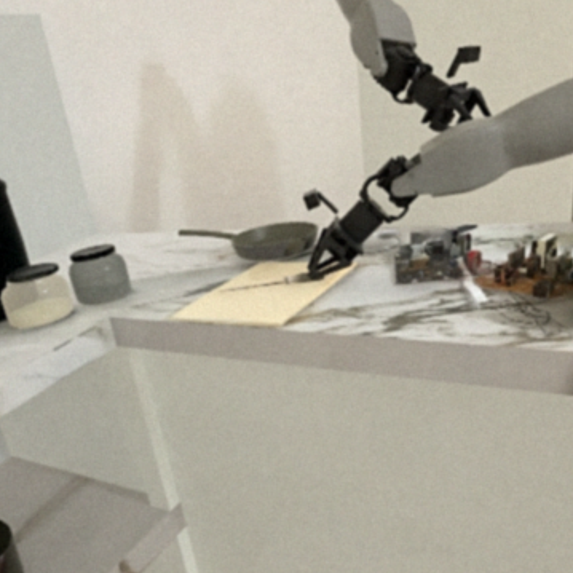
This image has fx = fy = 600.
Tell me the distance between the camera and the dark circuit board at (x=441, y=246). (Unit: centimeters) Roughly is fine. Digits only. Answer: 116
camera-to-jar at (x=99, y=264) minus camera-to-point (x=553, y=128), in centimeters? Roughly is fine. Digits only. Answer: 23
What depth would a depth sensor at the camera report for point (x=458, y=98), in centimeters? Roughly is fine. Digits only. Answer: 119
If you measured from the camera, how much farther would point (x=406, y=51) be than point (x=192, y=318), in centimeters? Roughly is fine. Digits only. Answer: 22
Would you say point (x=548, y=270) lies more than 70 cm from where the camera is? Answer: yep
camera to point (x=554, y=104) distance pls
(Unit: centimeters) Roughly is fine. Digits only. Answer: 94
